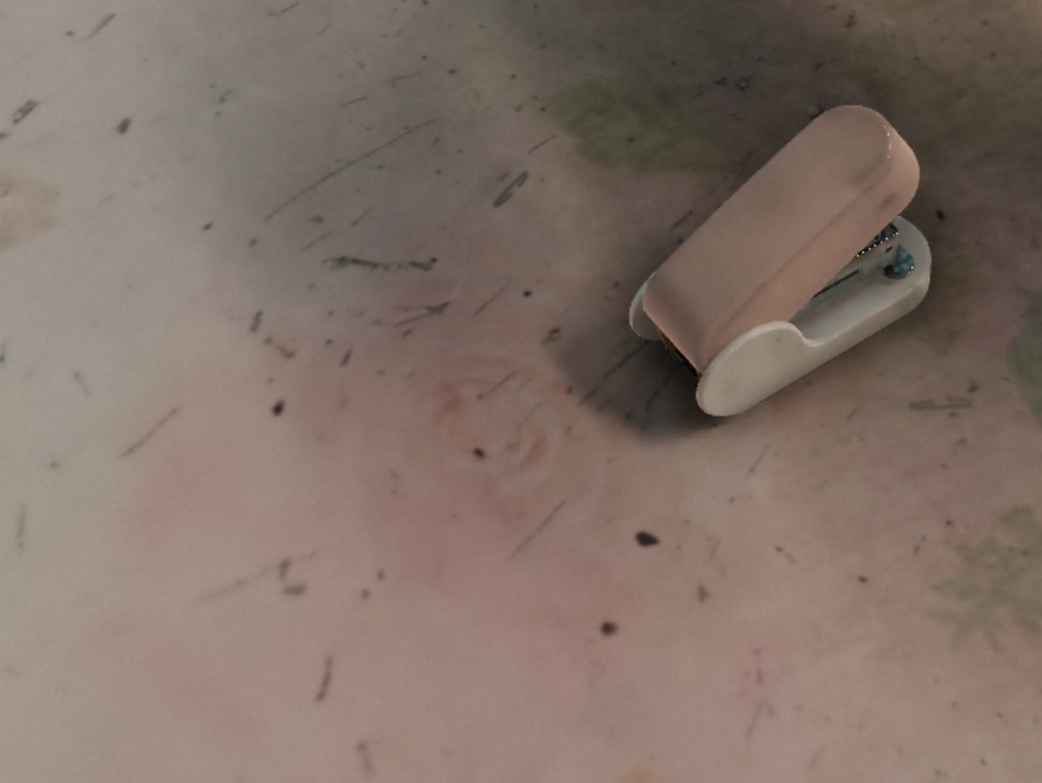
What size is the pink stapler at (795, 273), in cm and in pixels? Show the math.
True span ~ 6.1 cm
Edge pixels: (687, 368), (917, 168)
Span in the image = sqrt((917 - 687)**2 + (368 - 168)**2) = 305 px
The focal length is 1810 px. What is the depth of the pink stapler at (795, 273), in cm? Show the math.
Depth = focal length * true span / span in the image = 1810 * 6.1 / 305 = 36.2 cm
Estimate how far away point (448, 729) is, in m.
0.36
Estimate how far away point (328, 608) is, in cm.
38.6
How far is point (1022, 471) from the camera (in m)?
0.37
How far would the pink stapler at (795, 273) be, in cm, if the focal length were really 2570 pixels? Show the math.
Depth = focal length * true span / span in the image = 2570 * 6.1 / 305 = 51.4 cm
